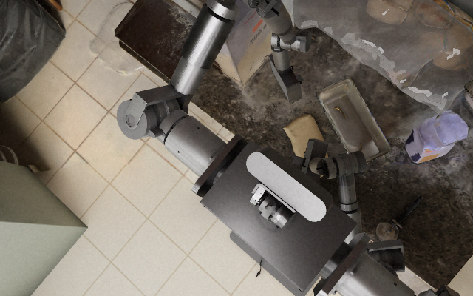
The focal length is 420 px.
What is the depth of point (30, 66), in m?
2.53
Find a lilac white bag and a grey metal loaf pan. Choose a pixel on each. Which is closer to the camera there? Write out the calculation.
Lilac white bag: pixel (436, 138), depth ≈ 129.1 cm
Grey metal loaf pan: pixel (348, 101), depth ≈ 150.3 cm
Compare the depths: 129.1 < 150.3
Answer: lilac white bag
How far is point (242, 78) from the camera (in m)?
1.50
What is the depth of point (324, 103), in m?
1.52
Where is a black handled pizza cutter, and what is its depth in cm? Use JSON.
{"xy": [392, 230], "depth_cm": 138.7}
